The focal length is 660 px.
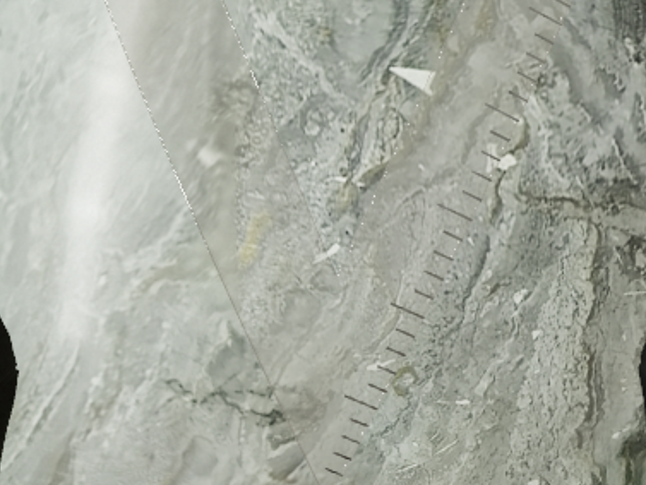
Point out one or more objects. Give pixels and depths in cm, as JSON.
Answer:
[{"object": "clear set square", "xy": [189, 71], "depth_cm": 11.5}]

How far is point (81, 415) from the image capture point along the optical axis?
0.301 metres

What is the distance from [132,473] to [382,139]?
198 millimetres

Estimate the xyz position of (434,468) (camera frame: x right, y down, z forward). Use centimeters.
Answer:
(5.2, 10.6, 29.6)

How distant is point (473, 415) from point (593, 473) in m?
0.072

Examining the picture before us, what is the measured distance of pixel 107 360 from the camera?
0.295m

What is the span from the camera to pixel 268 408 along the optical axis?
11.60 inches

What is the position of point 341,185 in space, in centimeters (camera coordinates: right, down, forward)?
(0.8, -2.4, 27.8)

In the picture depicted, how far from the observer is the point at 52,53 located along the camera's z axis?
0.905 ft

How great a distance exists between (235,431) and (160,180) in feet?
0.390

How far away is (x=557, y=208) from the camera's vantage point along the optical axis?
275mm

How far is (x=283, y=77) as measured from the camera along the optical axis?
27.2 cm

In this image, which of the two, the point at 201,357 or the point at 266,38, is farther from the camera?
the point at 201,357

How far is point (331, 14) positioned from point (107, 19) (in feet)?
0.324

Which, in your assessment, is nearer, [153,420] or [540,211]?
[540,211]

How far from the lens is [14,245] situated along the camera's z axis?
0.290 m

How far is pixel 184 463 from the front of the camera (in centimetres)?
30.1
